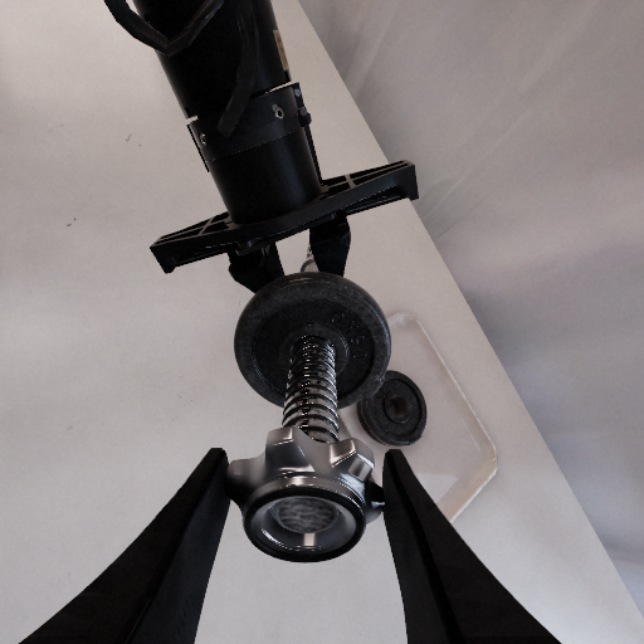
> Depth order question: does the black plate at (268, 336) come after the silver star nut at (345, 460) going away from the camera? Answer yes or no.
Yes.
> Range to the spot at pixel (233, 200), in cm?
17.4
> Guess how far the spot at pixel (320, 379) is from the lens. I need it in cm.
15.1
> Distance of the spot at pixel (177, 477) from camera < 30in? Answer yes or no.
Yes.
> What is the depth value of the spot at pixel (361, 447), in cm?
10.3
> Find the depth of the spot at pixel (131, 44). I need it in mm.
498
